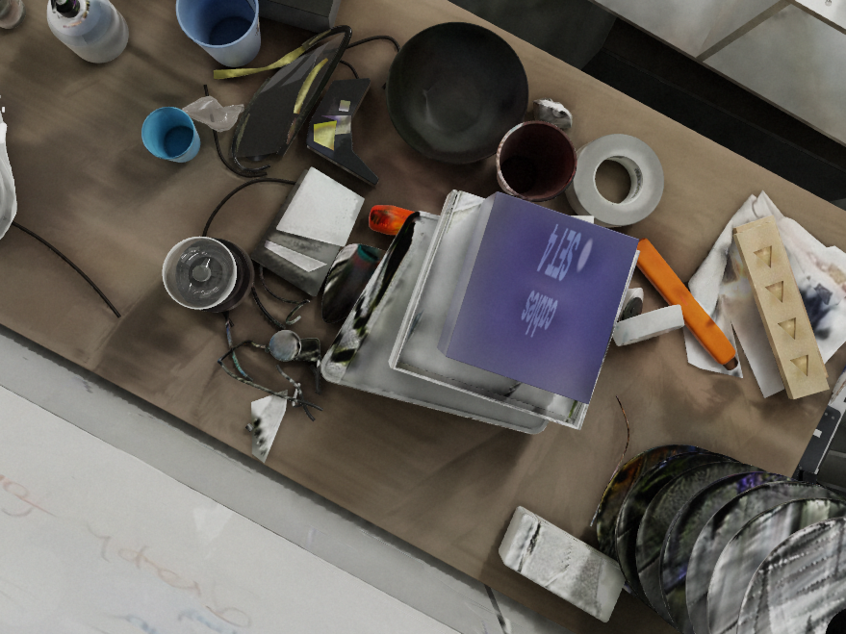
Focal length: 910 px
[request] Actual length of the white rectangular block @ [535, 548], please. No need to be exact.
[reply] About 15 cm
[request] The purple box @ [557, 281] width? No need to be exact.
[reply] About 16 cm
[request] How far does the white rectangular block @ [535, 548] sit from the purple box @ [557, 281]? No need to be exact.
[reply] About 37 cm
